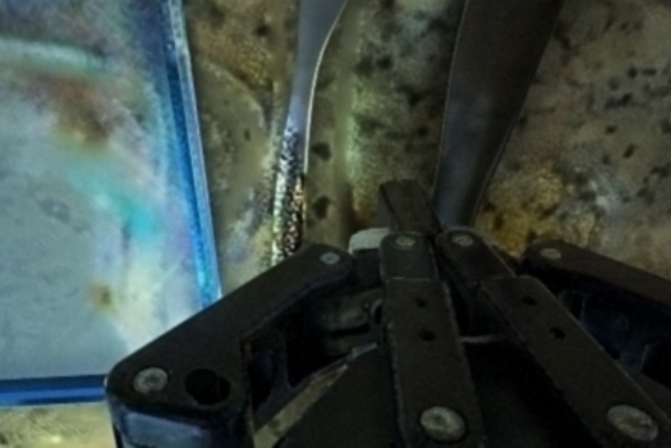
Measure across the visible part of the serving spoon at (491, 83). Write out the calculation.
Actual span: about 2.3 cm
Opposite edges: (452, 68), (526, 98)
Span in pixels = sqrt((526 - 452)^2 + (98 - 68)^2) = 80 px
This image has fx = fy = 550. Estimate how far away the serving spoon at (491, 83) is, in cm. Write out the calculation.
Distance = focal length * actual span / span in pixels = 550 * 2.3 / 80 = 15.8 cm
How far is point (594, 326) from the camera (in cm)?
12.2
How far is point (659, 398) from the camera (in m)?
0.085
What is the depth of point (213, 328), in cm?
9.7
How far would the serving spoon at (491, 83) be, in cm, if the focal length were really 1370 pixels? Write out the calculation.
Distance = focal length * actual span / span in pixels = 1370 * 2.3 / 80 = 39.4 cm
